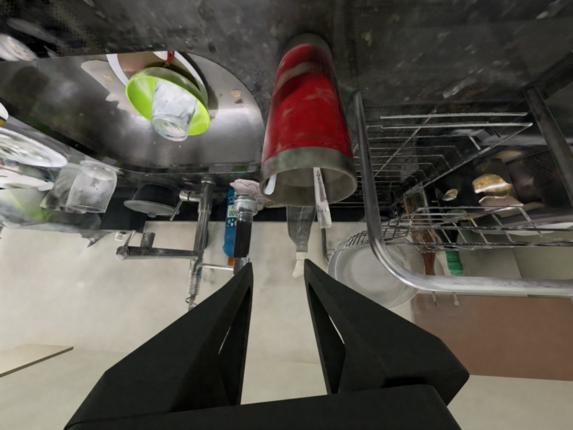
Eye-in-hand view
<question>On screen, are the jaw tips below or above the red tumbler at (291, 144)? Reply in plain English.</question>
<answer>In the image, the jaw tips are below the red tumbler at (291, 144).</answer>
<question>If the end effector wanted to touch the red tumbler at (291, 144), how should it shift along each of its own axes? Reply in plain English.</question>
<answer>Roughly 13 mm right, 76 mm up and 52 mm forward.</answer>
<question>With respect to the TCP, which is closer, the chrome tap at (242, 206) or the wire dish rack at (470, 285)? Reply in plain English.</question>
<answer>The wire dish rack is closer.</answer>
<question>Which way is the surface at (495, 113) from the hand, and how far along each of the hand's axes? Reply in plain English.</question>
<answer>It's 312 mm right, 114 mm up and 160 mm forward.</answer>
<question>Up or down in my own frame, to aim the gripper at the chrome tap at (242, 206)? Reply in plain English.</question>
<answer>In the end effector's frame, pointing straight at the chrome tap at (242, 206) requires the gripper to move down.</answer>
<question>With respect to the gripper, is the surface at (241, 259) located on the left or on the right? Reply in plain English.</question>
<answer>Going by the photo, left.</answer>
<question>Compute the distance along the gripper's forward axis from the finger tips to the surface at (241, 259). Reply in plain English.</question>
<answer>Looks like 169 mm.</answer>
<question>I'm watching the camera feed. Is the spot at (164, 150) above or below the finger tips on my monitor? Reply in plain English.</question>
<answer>In the frame, the spot at (164, 150) is above the finger tips.</answer>
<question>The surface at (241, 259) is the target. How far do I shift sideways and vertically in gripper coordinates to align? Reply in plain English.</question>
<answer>The sideways and vertical offset from the gripper's axis to the surface at (241, 259) is 65 mm left and 122 mm down.</answer>
